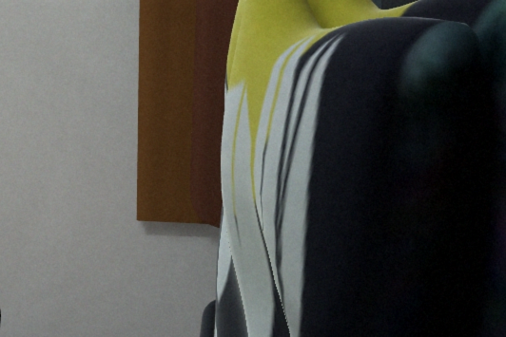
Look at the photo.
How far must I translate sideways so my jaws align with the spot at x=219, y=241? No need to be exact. left: 2 centimeters
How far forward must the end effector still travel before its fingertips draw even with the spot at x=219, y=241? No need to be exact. approx. 8 centimeters
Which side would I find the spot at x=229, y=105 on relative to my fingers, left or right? left
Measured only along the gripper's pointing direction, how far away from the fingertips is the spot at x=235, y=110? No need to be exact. approx. 3 centimeters
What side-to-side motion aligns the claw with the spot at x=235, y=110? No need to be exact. left: 1 centimeter
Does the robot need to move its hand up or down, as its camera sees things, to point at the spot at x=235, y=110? up
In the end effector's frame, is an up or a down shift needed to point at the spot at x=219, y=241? down
